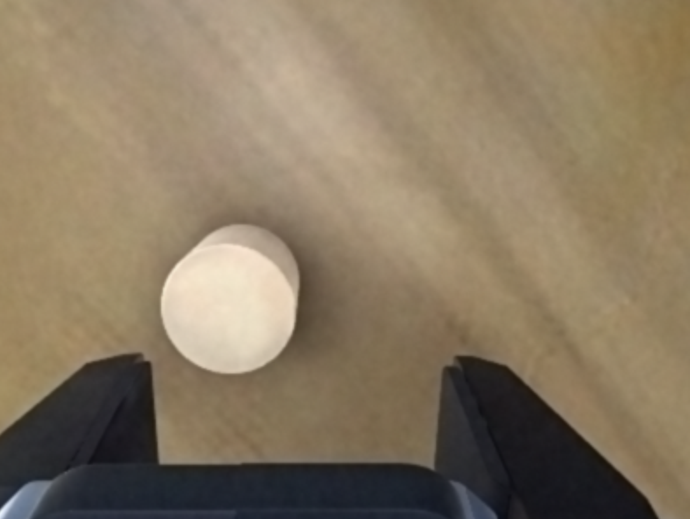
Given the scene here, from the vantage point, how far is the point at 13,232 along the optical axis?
15.8 cm

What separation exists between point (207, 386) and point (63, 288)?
46 millimetres

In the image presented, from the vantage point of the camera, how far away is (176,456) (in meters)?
0.171

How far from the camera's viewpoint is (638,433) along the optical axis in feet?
0.580

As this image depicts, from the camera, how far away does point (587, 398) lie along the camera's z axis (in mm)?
174

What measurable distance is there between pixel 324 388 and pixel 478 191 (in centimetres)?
6.7

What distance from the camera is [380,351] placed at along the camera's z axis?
16.8 cm

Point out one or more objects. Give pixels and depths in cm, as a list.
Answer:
- short light wooden cylinder (228, 316): 13.2 cm

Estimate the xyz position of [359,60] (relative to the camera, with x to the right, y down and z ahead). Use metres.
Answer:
(0.003, -0.047, 0.155)

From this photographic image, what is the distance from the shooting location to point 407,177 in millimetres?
160

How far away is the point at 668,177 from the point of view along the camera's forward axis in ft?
0.537

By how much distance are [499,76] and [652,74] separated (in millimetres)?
37

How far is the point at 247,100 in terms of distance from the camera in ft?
0.508

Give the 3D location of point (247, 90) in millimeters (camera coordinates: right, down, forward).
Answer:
(-24, -40, 154)
